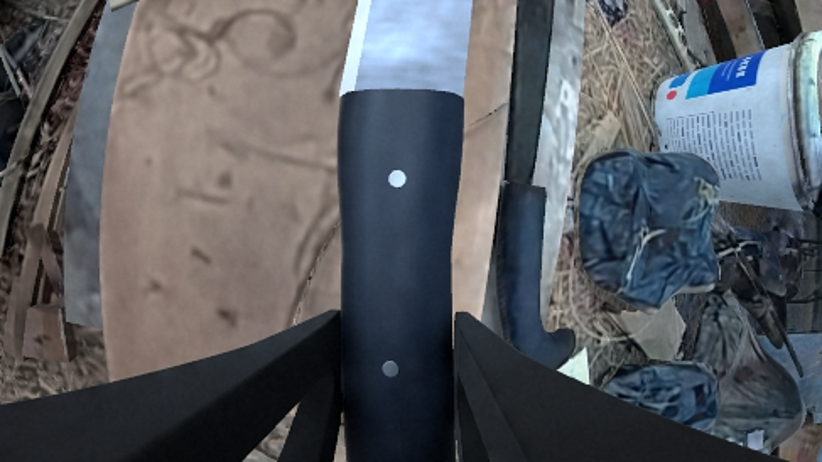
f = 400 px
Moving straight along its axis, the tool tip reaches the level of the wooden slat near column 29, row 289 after 0.116 metres.
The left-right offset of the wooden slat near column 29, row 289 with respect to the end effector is 0.347 metres to the left.
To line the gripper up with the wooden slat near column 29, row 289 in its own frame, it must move 0.087 metres down.
